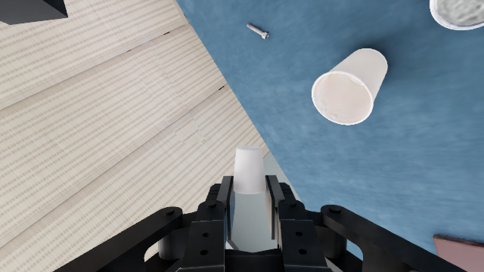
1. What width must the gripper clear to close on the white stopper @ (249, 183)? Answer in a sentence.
The white stopper @ (249, 183) measures 17 mm across.
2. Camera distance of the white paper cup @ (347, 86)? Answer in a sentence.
The camera's distance to the white paper cup @ (347, 86) comes out to 357 mm.
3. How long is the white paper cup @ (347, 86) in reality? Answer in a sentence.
The longest measurement of the white paper cup @ (347, 86) is around 101 mm.
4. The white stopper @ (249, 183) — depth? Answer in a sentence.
The white stopper @ (249, 183) lies at roughly 142 mm from the camera.
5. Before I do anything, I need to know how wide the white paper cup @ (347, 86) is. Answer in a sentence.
Measured across, the white paper cup @ (347, 86) comes to 68 mm.
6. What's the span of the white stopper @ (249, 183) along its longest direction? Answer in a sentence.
Measured end to end, the white stopper @ (249, 183) is approximately 28 mm.
